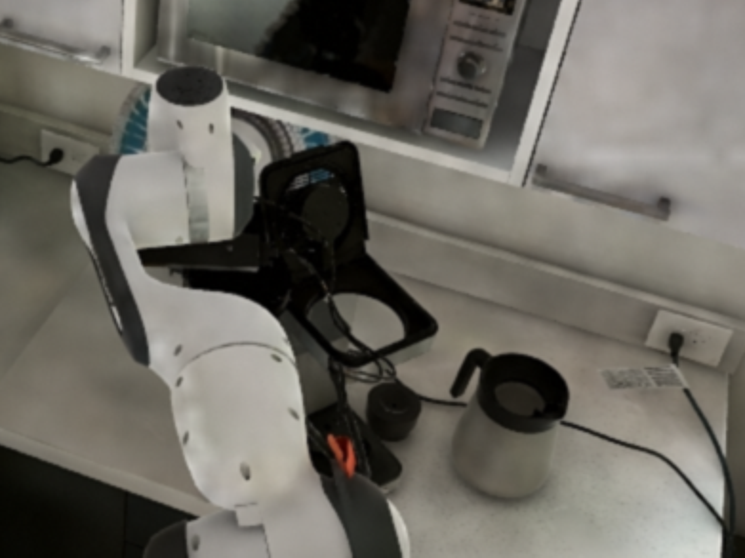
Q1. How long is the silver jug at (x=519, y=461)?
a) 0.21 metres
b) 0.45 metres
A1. a) 0.21 metres

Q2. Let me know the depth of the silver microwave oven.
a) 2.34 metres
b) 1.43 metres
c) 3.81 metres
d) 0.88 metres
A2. b) 1.43 metres

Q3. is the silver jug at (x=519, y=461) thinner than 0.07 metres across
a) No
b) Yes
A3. a) No

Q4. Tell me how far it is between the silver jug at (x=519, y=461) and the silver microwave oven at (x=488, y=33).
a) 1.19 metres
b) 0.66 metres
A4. b) 0.66 metres

